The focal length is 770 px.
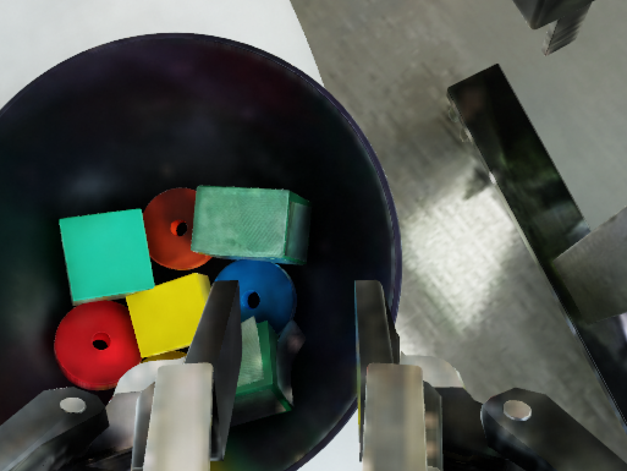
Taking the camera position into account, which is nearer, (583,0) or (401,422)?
(401,422)

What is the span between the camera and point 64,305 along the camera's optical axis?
32.7cm

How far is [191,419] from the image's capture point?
121 mm

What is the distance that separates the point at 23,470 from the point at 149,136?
0.735ft

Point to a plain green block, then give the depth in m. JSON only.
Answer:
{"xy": [117, 252], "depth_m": 0.311}

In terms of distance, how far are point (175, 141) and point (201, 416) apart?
22.4 centimetres

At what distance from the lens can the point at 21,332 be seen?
0.310 metres

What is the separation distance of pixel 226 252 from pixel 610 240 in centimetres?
54.8

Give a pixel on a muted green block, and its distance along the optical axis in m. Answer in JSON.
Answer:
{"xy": [286, 214], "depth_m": 0.291}

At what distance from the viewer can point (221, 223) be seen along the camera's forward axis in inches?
11.75

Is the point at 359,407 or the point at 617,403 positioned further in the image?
the point at 617,403

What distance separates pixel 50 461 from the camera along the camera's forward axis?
0.124m

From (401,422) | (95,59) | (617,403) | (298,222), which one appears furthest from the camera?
(617,403)

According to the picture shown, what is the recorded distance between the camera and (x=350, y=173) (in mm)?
297

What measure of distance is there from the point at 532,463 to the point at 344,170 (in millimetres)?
188

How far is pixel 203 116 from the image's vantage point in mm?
322

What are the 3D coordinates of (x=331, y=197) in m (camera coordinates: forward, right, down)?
(0.315, 0.007, -0.015)

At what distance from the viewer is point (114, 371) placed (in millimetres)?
311

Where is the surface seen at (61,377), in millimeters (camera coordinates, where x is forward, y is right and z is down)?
(314, -102, 58)
